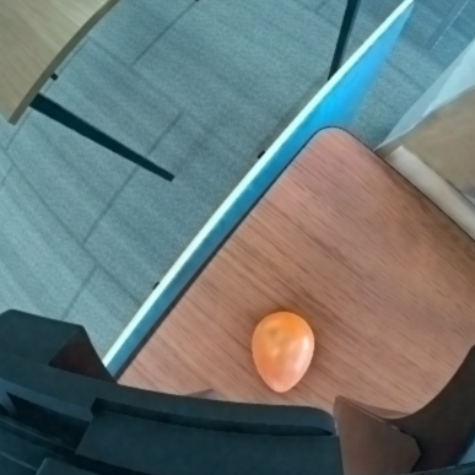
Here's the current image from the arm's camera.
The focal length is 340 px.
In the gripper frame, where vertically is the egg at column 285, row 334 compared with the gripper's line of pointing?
2.5 centimetres up

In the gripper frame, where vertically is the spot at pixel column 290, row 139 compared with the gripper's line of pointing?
10.6 centimetres up

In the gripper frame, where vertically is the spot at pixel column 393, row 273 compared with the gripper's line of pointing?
3.6 centimetres up

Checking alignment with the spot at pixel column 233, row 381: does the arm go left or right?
Left

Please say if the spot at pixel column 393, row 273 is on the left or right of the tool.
Right

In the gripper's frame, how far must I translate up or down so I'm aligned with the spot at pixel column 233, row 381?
2.2 centimetres down

